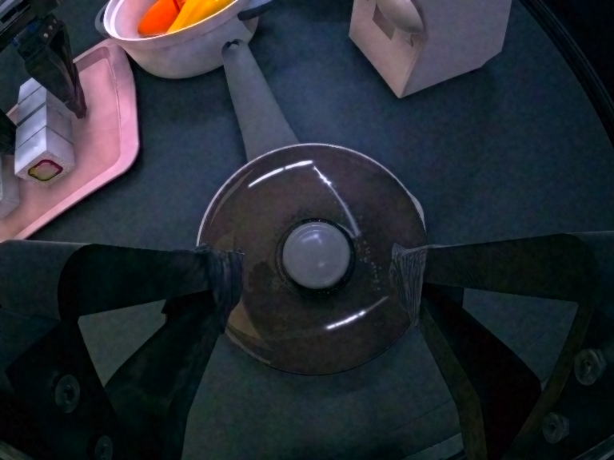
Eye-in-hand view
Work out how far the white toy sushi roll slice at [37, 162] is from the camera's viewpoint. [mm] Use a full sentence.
Measured from the camera, the white toy sushi roll slice at [37, 162] is 153 millimeters away.
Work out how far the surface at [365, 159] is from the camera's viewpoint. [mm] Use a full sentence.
Measured from the camera, the surface at [365, 159] is 146 millimeters away.
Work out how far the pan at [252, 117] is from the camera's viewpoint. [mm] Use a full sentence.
Measured from the camera, the pan at [252, 117] is 157 millimeters away.
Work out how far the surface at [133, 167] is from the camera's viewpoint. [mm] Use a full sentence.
Measured from the camera, the surface at [133, 167] is 188 millimeters away.
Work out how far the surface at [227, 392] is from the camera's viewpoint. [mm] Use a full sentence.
Measured from the camera, the surface at [227, 392] is 164 millimeters away.
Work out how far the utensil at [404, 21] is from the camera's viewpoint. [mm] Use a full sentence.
Measured from the camera, the utensil at [404, 21] is 111 millimeters away.
